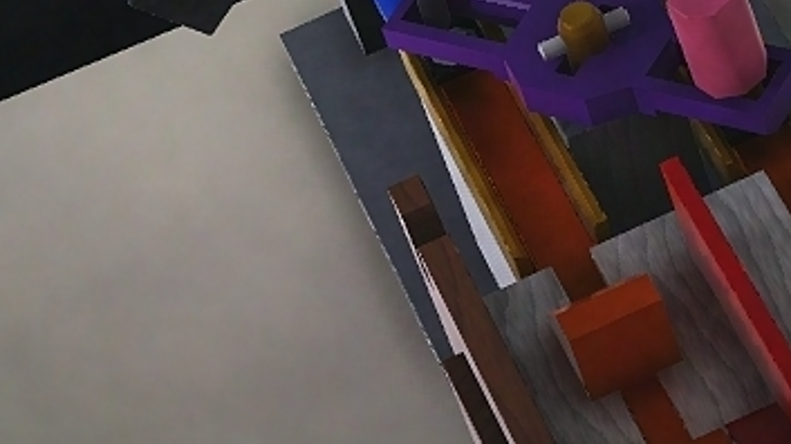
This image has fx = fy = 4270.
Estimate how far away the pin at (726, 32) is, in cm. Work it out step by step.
Real span ≈ 1.6 cm
Endpoints: (681, 48), (755, 22)
Span in pixels = √((755 - 681)² + (48 - 22)²) = 78 px
Depth = focal length × real span / span in pixels = 4270 × 1.6 / 78 = 87.6 cm
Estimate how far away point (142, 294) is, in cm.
103.1
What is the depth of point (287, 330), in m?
1.009
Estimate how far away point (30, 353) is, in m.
1.028
